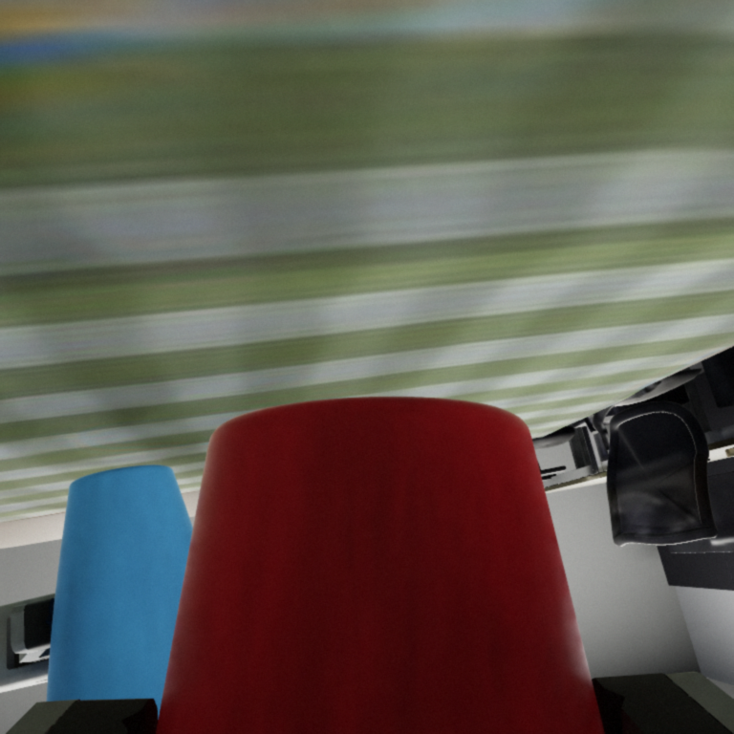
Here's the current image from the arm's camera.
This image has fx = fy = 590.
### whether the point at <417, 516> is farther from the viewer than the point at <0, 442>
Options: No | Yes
No

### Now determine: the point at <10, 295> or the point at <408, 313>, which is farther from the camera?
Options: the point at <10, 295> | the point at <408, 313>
the point at <408, 313>

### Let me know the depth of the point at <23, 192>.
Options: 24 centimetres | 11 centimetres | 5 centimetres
11 centimetres

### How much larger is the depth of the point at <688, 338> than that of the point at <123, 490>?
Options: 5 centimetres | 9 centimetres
9 centimetres

